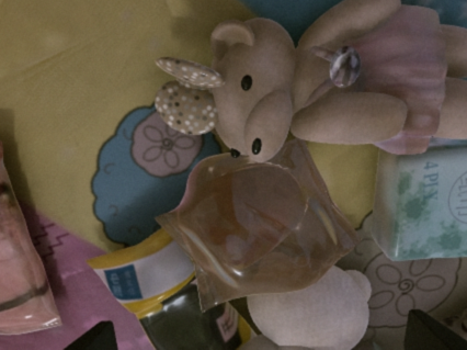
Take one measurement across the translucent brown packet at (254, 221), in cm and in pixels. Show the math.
Physical size ~ 5.8 cm
Edge pixels: (220, 154), (290, 292)
Apparent size = sqrt((290 - 220)**2 + (292 - 154)**2) = 155 px
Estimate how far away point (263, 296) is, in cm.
17.7
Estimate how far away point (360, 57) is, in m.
0.139
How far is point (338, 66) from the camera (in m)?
0.138
